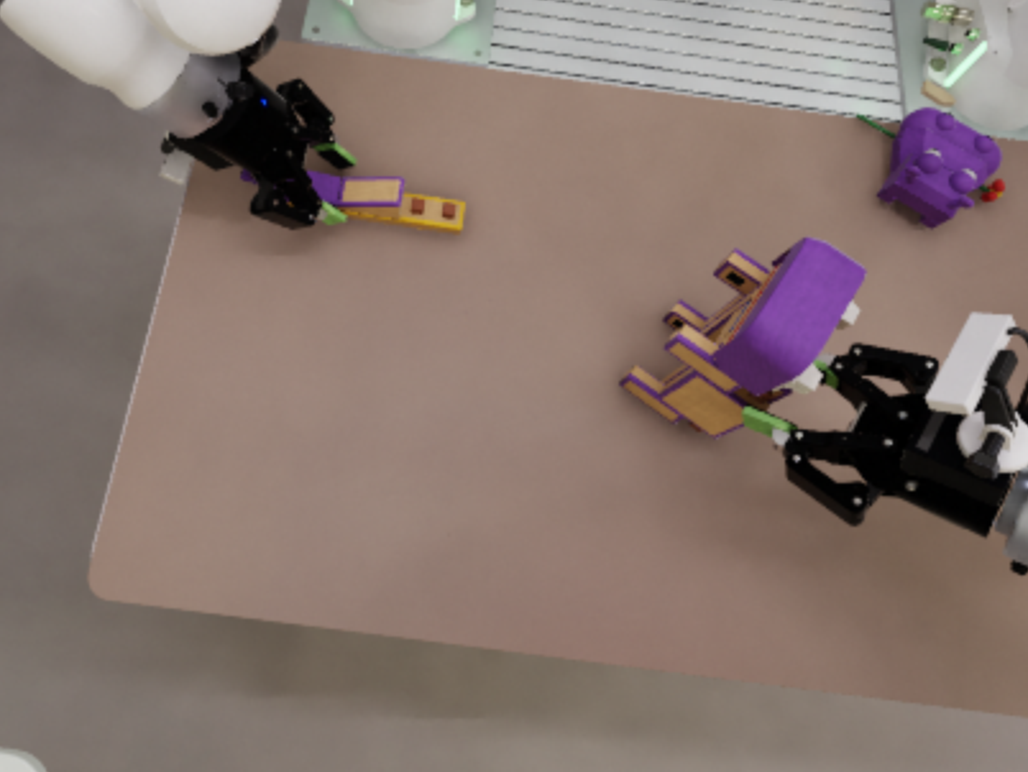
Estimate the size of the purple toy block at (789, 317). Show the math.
Actual size ≈ 12.0 cm
Endpoints: (744, 385), (836, 248)
Apparent size = √((836 − 744)² + (385 − 248)²) = 165 px
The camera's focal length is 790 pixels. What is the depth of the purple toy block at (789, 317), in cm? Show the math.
Depth = focal length × actual size / apparent size = 790 × 12.0 / 165 = 57.5 cm
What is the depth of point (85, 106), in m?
1.831
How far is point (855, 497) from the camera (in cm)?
55.0
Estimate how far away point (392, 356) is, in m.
0.772
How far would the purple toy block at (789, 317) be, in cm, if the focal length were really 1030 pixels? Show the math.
Depth = focal length × actual size / apparent size = 1030 × 12.0 / 165 = 74.9 cm
